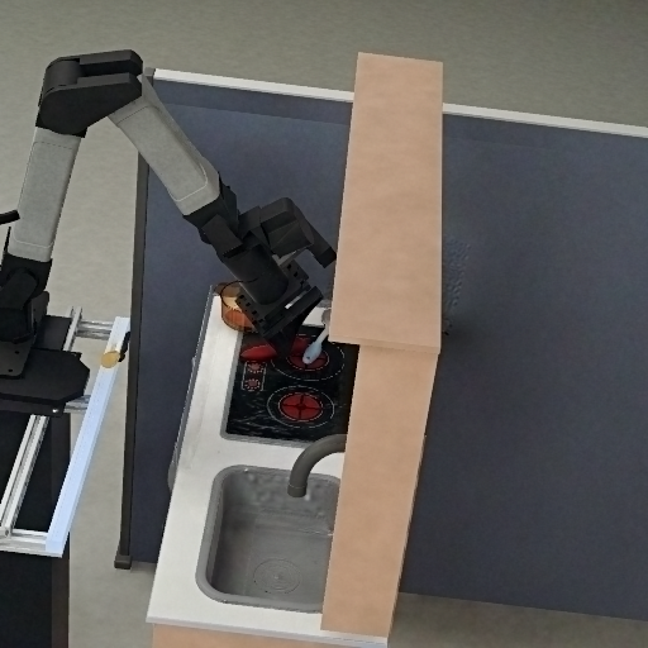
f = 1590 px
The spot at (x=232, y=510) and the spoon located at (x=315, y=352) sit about 29 centimeters from each other.
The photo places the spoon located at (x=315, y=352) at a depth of 227 centimeters.
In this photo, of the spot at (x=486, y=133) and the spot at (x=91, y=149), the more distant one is the spot at (x=91, y=149).
